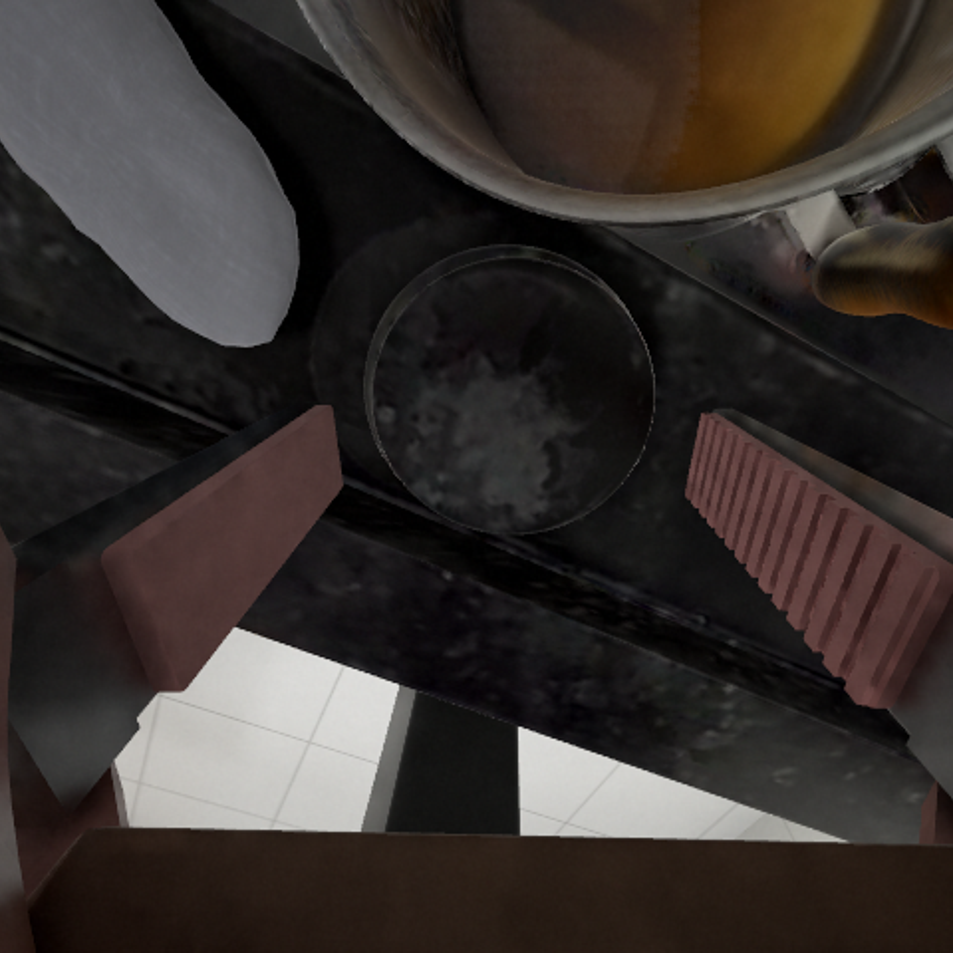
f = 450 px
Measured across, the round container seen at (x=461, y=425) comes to 68 mm.
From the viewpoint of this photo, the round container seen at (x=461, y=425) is 111 mm away.
